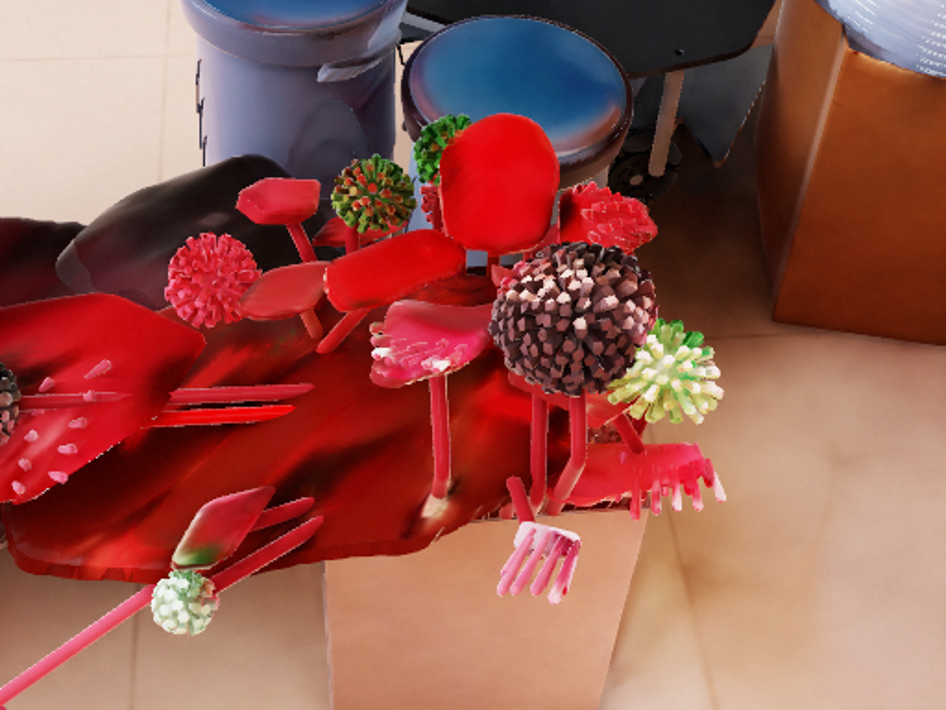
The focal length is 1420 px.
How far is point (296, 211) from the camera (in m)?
1.302
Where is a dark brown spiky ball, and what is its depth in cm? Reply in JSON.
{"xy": [577, 320], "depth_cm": 101.7}
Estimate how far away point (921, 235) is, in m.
1.666
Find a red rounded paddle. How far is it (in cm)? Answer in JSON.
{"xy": [435, 257], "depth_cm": 122.7}
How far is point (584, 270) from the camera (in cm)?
102.2
